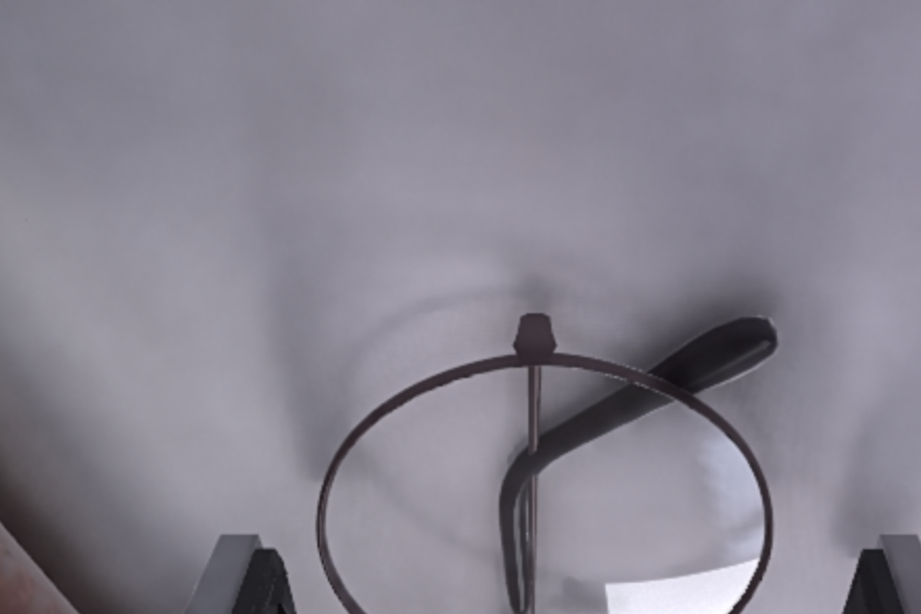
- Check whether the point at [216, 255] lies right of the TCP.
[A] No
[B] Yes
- A
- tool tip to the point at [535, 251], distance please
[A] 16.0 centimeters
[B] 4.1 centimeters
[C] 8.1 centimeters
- B
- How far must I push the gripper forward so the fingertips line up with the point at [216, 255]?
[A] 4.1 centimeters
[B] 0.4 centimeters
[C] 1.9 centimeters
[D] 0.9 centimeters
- C
